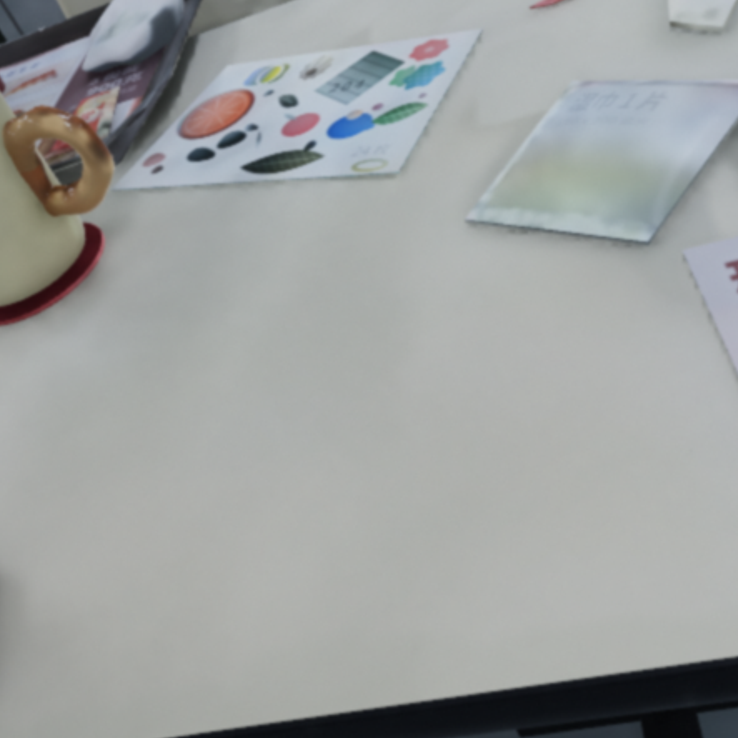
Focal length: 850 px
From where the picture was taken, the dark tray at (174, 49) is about 65 centimeters away.
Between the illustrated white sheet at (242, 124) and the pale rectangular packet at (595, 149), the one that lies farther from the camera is the illustrated white sheet.
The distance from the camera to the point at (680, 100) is 39 centimeters.
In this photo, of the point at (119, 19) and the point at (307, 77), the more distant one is the point at (119, 19).
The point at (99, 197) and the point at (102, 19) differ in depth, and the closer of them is the point at (99, 197).
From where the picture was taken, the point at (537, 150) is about 41 centimeters away.
